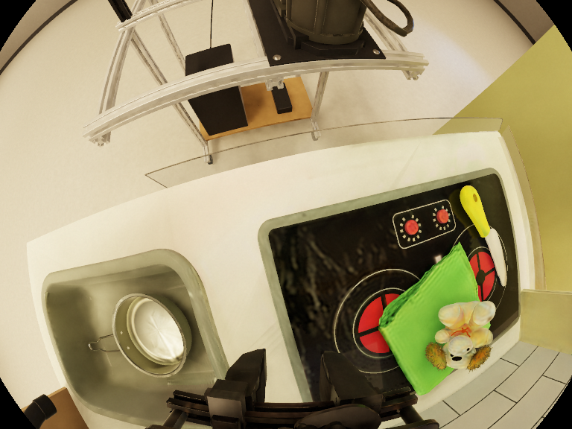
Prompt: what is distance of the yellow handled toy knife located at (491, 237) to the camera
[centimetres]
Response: Approx. 16 cm

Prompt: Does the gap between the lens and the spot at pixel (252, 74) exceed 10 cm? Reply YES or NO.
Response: YES

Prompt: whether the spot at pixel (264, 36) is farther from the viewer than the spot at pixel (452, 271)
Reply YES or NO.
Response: YES

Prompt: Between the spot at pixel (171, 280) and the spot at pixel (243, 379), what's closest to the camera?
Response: The spot at pixel (243, 379)

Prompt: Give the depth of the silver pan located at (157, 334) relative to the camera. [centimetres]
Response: Approx. 21 cm

